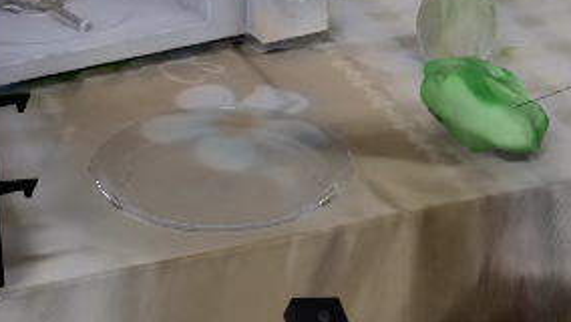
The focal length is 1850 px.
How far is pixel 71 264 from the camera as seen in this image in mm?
1590

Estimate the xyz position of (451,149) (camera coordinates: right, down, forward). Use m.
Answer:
(0.159, -0.011, 1.777)

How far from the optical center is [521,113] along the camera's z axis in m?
1.734

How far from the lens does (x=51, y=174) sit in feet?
5.693

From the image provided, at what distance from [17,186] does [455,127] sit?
0.456m

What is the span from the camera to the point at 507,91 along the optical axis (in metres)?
1.749

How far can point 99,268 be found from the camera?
1584 millimetres

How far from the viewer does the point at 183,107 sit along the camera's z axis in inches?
73.20

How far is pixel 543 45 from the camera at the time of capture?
1992mm

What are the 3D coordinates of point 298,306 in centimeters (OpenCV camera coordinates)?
(1.0, 10.8, 137.7)

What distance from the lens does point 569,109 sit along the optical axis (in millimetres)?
1853
